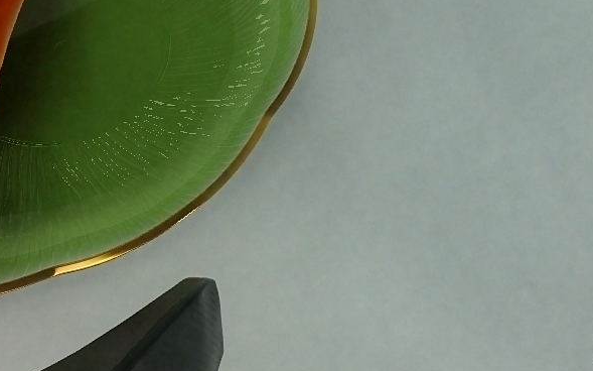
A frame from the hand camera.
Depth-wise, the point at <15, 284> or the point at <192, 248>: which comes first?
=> The point at <15, 284>.
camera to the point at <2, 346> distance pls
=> 208 mm.
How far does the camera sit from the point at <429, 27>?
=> 244 mm.
